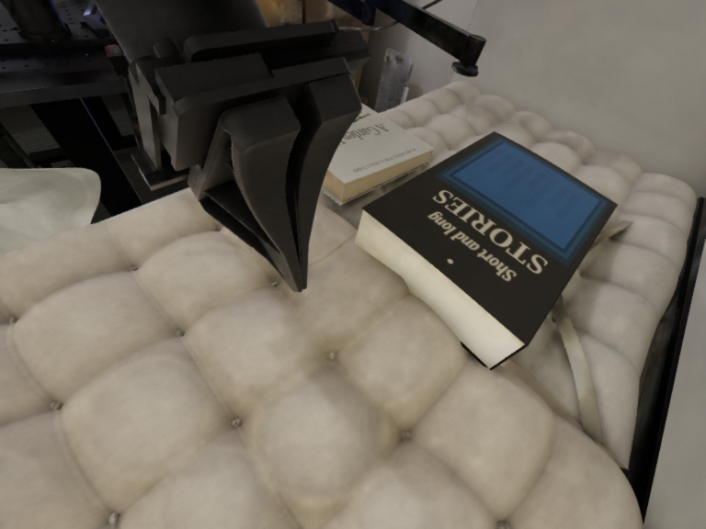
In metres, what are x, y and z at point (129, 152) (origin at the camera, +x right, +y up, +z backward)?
(-1.154, 0.576, -1.486)

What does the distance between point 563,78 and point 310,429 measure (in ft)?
2.01

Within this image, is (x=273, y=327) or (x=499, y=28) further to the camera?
(x=499, y=28)

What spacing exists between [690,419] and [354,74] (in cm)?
186.0

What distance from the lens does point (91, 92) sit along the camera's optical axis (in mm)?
451

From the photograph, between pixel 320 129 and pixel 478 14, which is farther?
pixel 478 14

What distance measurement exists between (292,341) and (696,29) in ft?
1.96

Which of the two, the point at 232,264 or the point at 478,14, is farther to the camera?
the point at 478,14

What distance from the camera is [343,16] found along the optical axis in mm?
1342

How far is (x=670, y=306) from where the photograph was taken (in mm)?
289

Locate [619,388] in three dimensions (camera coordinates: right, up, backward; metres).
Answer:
(0.181, -0.085, -0.196)

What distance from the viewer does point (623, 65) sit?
0.41 m

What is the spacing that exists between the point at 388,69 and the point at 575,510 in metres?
1.94

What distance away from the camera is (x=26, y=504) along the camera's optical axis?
0.13 meters

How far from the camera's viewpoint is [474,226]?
219mm

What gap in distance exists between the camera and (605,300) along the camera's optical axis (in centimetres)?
24.0

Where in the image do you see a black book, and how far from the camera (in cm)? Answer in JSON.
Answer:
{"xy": [461, 225], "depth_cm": 21.8}

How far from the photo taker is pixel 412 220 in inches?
8.41
